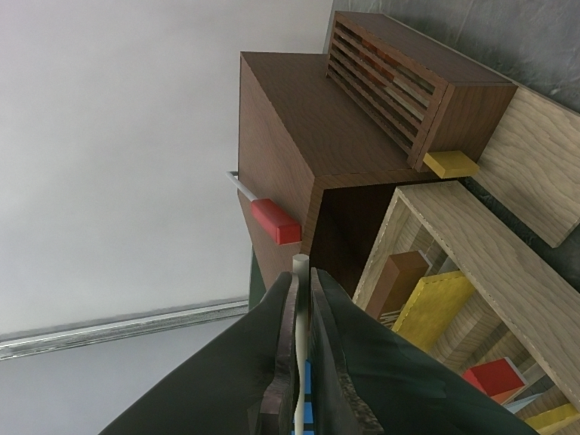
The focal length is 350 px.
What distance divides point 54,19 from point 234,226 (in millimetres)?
418

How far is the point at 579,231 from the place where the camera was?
174 mm

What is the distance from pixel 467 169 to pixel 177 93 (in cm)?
39.6

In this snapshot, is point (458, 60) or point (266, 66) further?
point (266, 66)

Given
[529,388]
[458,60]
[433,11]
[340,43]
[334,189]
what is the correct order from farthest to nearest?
[334,189]
[340,43]
[433,11]
[458,60]
[529,388]

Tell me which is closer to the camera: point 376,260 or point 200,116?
point 376,260

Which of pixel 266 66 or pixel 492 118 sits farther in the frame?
pixel 266 66

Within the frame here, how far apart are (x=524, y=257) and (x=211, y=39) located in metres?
0.410

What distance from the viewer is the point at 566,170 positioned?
173mm

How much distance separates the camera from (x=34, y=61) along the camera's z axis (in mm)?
398

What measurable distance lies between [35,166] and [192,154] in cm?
21.5

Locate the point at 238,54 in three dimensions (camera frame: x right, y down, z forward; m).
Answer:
(-0.067, -0.212, 0.453)

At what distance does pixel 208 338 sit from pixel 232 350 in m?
0.832

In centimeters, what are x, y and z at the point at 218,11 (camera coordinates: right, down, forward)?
(-8.4, -24.3, 41.1)

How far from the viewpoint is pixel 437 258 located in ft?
0.711

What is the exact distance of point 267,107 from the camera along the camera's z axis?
27.6 cm

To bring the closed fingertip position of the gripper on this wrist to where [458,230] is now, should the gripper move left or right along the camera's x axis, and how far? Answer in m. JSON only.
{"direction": "right", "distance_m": 0.091}

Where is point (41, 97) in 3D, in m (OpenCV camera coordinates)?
(-0.305, -0.148, 0.427)

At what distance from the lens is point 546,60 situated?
0.592 ft

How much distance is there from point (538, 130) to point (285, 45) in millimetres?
359

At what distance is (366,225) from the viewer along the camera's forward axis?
0.361m

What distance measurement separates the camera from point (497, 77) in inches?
7.80

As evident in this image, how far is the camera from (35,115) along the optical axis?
440mm

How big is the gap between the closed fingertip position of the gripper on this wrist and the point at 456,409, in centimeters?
7.2

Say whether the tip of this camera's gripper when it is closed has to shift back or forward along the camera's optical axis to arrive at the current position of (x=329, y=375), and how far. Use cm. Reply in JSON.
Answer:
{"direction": "back", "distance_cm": 5.3}

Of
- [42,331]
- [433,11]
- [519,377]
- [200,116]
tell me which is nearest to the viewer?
[519,377]

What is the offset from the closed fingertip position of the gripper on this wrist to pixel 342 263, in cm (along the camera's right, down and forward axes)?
(5.5, 1.8, 27.2)
